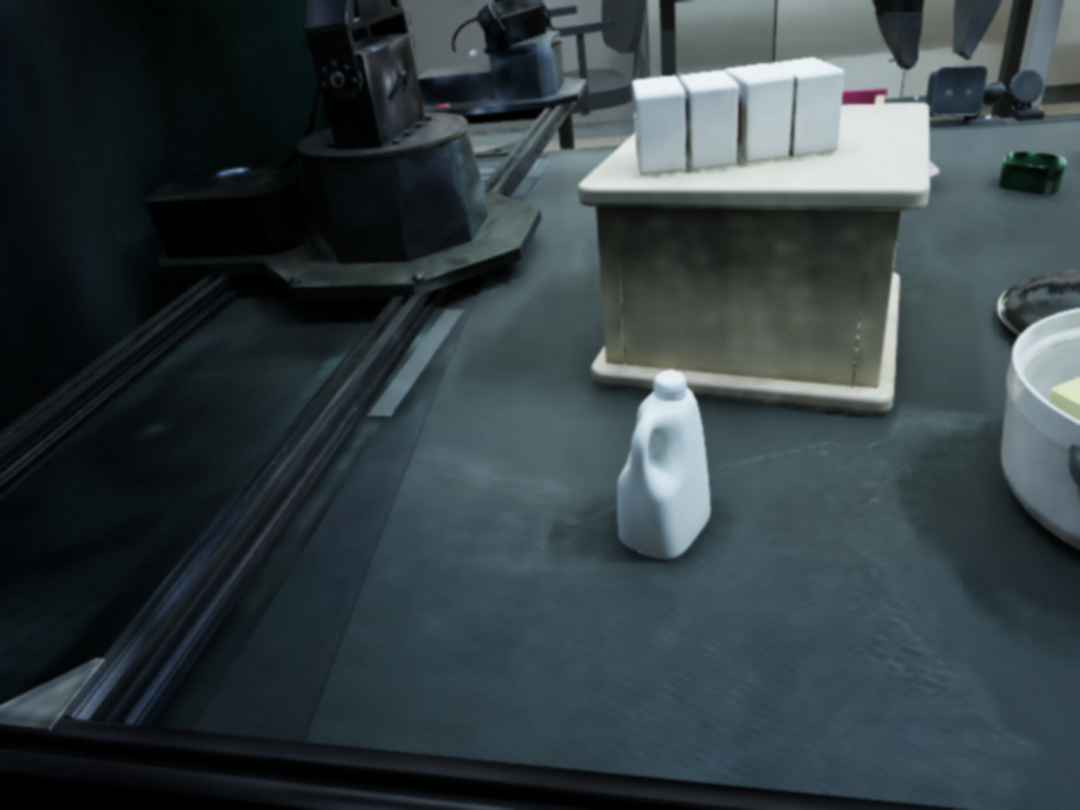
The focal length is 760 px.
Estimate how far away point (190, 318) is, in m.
0.544
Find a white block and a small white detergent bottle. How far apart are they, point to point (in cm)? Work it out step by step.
White block: pixel (809, 92), depth ≈ 34.0 cm
Small white detergent bottle: pixel (671, 481), depth ≈ 28.6 cm
Gap in the image plane ≈ 18.2 cm
Depth gap = 34.0 - 28.6 = 5.4 cm
Straight-line distance = √(gap in the image plane² + depth gap²) = √(18.2² + 5.4²) = 19.0 cm
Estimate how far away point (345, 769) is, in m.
0.220
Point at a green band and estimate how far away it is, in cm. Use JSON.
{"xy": [1030, 175], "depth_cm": 57.2}
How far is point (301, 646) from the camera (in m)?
0.286
